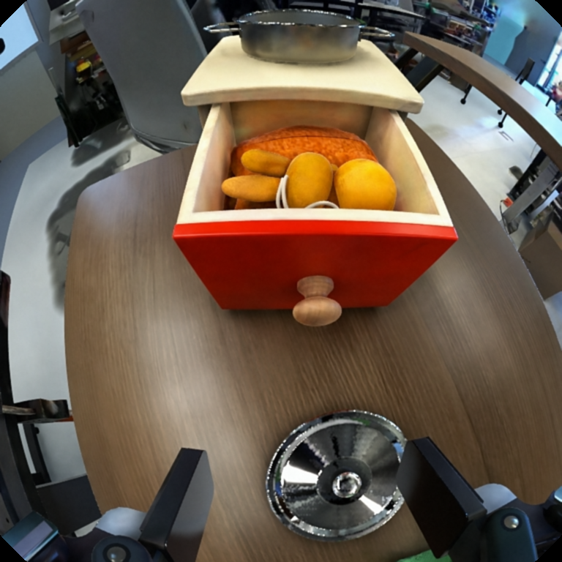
Query: Let me know the depth of the pot lid near <342, 489>. Use mm. Reply in plain English.
Result: 117 millimeters, roughly.
Query: So which is further, pixel <355, 63> or the stuffed animal near <327, 184>? Reply in plain English.
Result: Pixel <355, 63> is further.
Query: From the silver pot near <302, 43>, how far is the stuffed animal near <327, 184>, in mm? Reply in plain English.
Result: roughly 105 millimeters
Query: I want the one farther from the camera, the silver pot near <302, 43> or pixel <143, 152>. Reply in plain English.
Result: Pixel <143, 152> lies farther out.
Query: how far away is pixel <214, 10> from the camera in this shot
Use mm. Reply in plain English.
Result: Close to 427 millimeters.
